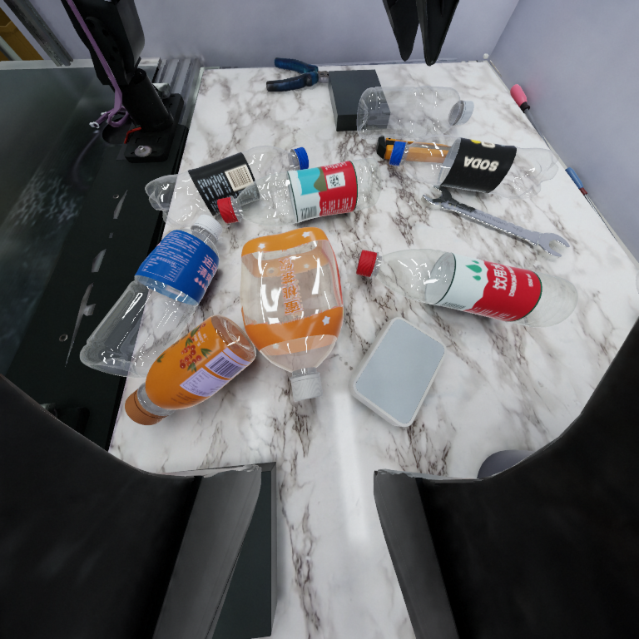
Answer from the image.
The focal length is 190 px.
How far should the jaws open to grab the small orange plastic bottle @ (185, 371)?
A) 6.1 centimetres
B) 2.9 centimetres
A

How far should the jaws open to grab the large plastic bottle @ (293, 295)?
A) 10.8 centimetres
B) 36.7 centimetres
C) 16.2 centimetres
D) 24.4 centimetres
A

How far should the jaws open to grab the plastic bottle @ (435, 283)?
A) 2.8 centimetres
B) 6.0 centimetres
C) 1.3 centimetres
B

